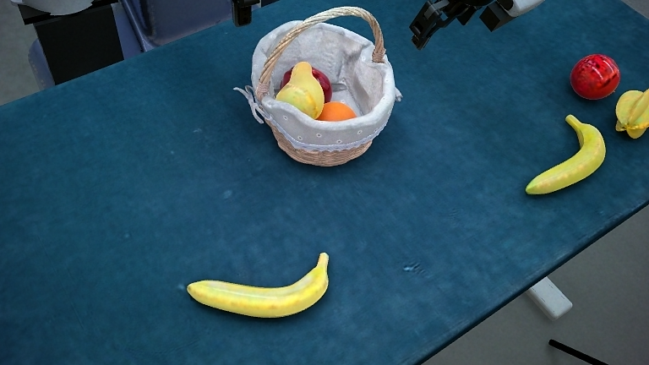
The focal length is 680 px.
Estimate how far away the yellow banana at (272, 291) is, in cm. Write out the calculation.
Real size ≈ 15.7 cm
Edges: (210, 306), (327, 279)
Apparent size = √((327 - 210)² + (306 - 279)²) = 120 px
Distance from the camera = focal length × real size / apparent size = 680 × 15.7 / 120 = 89.0 cm
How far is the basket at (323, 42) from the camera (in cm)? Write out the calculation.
Real size ≈ 21.0 cm
Edges: (270, 127), (383, 42)
Apparent size = √((383 - 270)² + (127 - 42)²) = 141 px
Distance from the camera = focal length × real size / apparent size = 680 × 21.0 / 141 = 101.3 cm
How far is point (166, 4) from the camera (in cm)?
135.2
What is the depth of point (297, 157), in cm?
104.7
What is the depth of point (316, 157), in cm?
101.3
